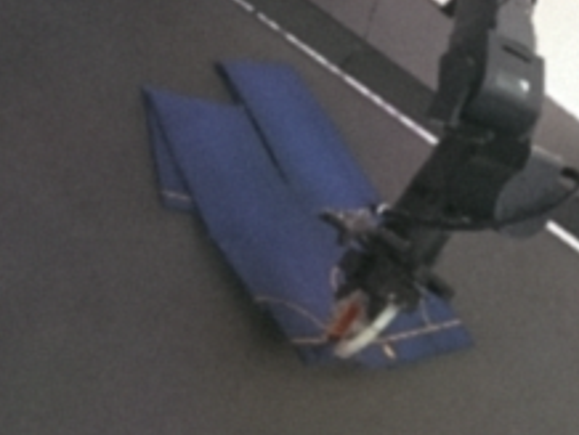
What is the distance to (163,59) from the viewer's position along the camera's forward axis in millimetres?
1022

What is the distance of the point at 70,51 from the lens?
94.2 cm

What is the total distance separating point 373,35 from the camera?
4.071 feet

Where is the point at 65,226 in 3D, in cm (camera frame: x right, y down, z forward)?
(-18.8, 0.8, 79.2)

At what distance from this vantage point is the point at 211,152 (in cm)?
95.2

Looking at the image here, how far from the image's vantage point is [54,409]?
67.4 centimetres

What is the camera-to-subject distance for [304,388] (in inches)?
32.70

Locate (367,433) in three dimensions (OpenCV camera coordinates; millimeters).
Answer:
(70, 194, 840)

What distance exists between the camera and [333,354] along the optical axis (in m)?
0.798

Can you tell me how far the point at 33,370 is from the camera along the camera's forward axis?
0.685 meters

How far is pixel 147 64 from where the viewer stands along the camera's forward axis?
1.000 m
